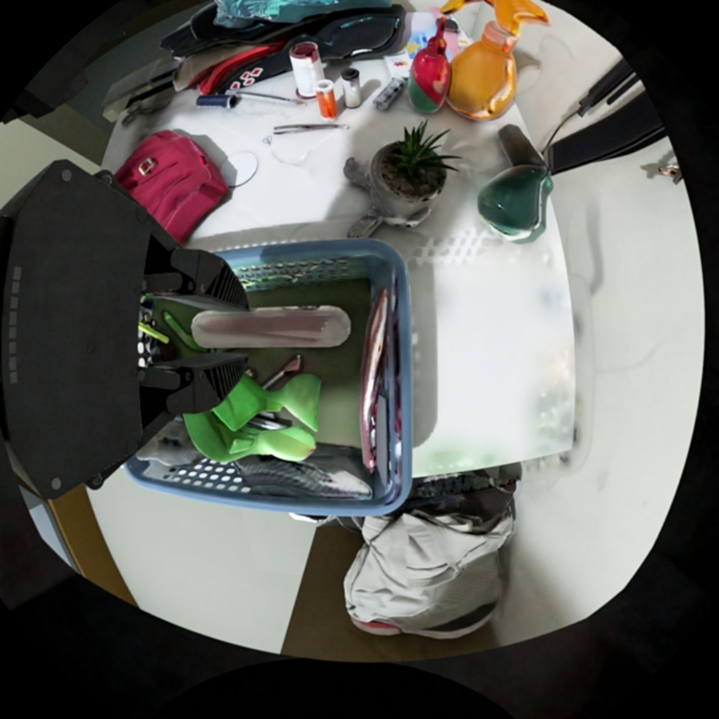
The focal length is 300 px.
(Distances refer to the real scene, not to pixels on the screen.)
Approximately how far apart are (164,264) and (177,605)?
6.598 ft

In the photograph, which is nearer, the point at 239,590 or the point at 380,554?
the point at 380,554

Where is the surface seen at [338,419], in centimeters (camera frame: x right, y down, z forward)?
(-1.9, 5.6, 27.2)

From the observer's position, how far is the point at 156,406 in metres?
0.104

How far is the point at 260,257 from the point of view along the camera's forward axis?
21.0 centimetres

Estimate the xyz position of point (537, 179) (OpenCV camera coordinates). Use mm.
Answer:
(161, -163, 200)

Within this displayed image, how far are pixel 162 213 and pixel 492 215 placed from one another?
0.343m

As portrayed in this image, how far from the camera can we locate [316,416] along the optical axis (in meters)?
0.252

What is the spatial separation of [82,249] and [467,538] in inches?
19.82

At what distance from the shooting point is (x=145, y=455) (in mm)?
219

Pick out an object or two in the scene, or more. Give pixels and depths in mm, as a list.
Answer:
- small plant [417,176]: 215 mm
- bright green cloth [202,427]: 236 mm
- white round disc [242,173]: 277 mm
- long case [335,322]: 238 mm

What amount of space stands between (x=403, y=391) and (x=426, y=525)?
10.13 inches

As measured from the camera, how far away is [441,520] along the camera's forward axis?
0.368 metres

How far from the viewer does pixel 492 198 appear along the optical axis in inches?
8.99

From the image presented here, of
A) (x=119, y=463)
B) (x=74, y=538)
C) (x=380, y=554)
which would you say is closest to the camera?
(x=119, y=463)

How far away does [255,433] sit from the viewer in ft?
0.840

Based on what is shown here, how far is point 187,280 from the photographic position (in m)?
0.117

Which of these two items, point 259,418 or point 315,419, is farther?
point 259,418
